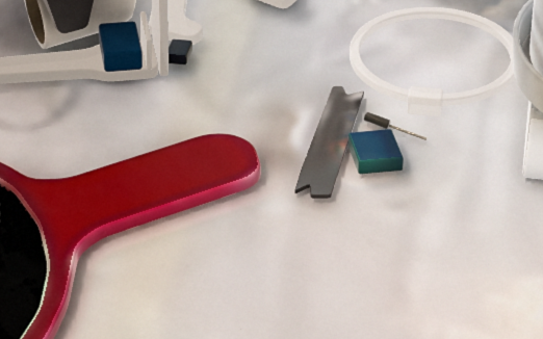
How far away does the white plastic ring at (420, 98) sit from the point where this was shot? (Unit: cm) Answer: 53.1
How far away does the flat grey metal strip at (331, 160) sit from the point where this was shot? (Unit: cm) Answer: 51.5
How far away does the spot at pixel (537, 160) sit from the point where this was shot? (Unit: cm) Answer: 50.3
How far away does the spot at pixel (537, 151) sit from the point where this was shot? (Unit: cm) Answer: 50.1
